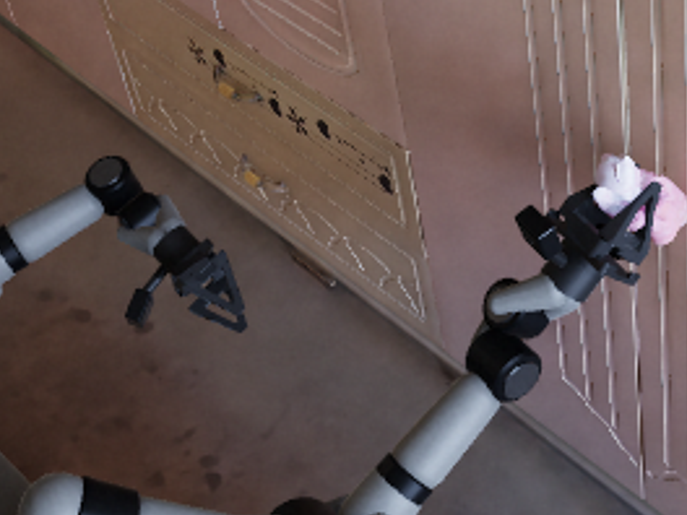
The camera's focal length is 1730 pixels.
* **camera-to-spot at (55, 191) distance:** 3.1 meters
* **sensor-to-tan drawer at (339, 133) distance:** 2.4 meters
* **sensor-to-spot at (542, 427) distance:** 2.5 meters
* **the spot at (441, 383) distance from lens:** 2.7 meters
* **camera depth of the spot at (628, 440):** 2.3 meters
